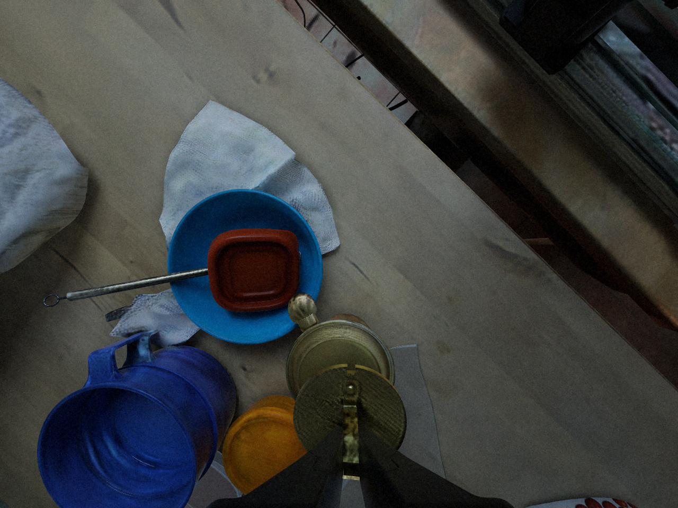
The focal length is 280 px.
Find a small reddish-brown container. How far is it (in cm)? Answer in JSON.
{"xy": [250, 260], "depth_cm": 21.0}
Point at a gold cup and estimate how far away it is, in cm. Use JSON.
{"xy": [305, 319], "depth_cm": 18.7}
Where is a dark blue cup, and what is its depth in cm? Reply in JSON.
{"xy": [107, 436], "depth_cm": 22.4}
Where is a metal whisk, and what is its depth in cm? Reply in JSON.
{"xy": [78, 294], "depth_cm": 18.4}
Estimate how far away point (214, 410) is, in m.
0.210
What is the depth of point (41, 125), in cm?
20.7
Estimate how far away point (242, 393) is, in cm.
25.8
